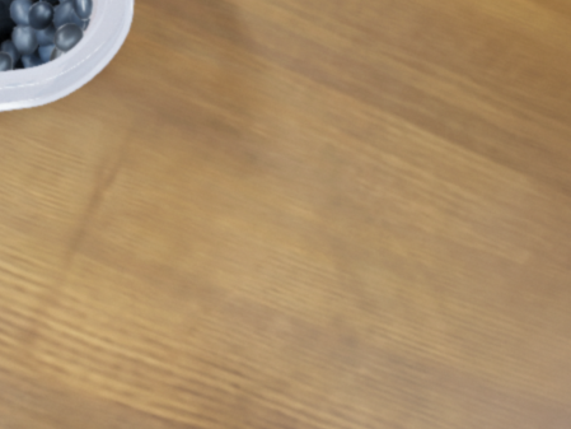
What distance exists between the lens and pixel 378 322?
473 mm

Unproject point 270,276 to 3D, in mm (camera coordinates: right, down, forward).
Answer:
(-6, 23, 466)

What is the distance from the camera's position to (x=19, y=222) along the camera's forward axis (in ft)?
1.465

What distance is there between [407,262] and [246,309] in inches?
2.63

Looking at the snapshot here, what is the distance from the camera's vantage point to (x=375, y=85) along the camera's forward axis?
493mm

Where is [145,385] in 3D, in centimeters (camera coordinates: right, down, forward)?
(-5.0, 6.1, 44.6)

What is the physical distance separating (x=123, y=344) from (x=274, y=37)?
0.440 ft

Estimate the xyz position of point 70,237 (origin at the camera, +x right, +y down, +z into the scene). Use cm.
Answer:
(-7.8, 0.8, 45.0)

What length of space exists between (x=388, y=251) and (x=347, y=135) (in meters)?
0.048

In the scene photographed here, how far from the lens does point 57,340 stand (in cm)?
44.1

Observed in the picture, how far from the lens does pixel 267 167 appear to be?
1.557ft

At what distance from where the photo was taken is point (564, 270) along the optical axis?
0.497 m

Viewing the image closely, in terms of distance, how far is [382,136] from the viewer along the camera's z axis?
19.27 inches

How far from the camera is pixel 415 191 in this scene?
19.21 inches

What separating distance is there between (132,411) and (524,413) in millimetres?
150

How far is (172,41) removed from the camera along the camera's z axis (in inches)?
18.74
